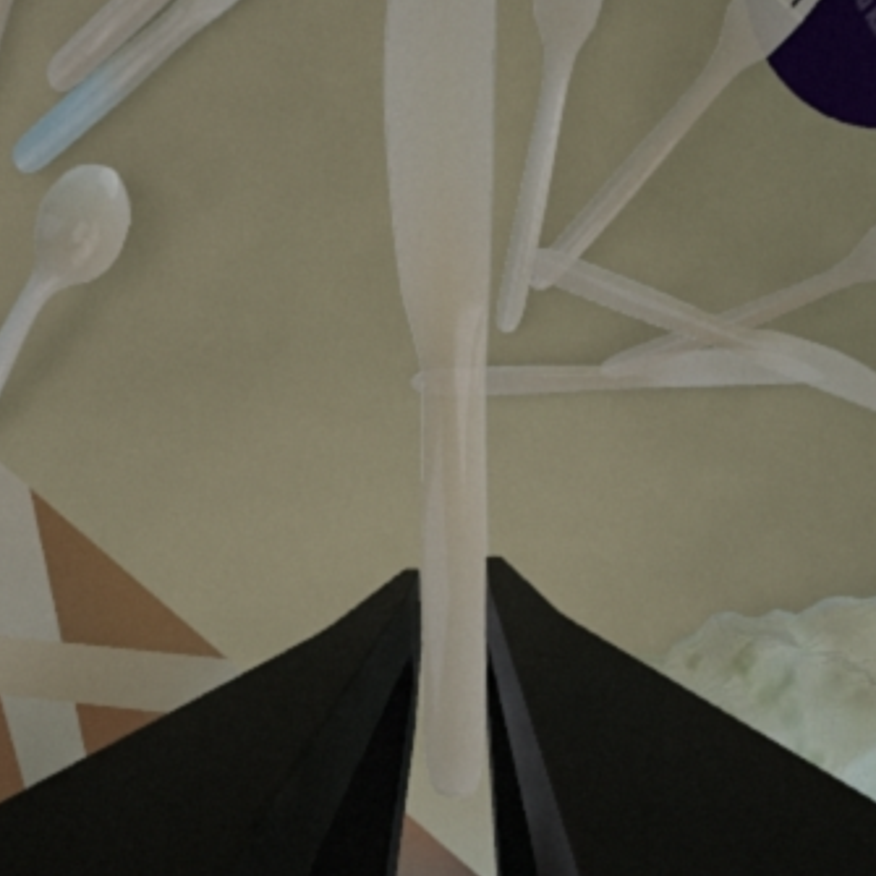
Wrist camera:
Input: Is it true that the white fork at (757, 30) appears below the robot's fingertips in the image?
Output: No.
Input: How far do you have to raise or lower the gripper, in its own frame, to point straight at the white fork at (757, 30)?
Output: 126 mm up.
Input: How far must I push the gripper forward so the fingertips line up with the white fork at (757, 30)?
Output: About 130 mm.
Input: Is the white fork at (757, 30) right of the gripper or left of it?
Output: Right.
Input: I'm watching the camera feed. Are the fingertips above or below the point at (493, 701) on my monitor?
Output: Above.
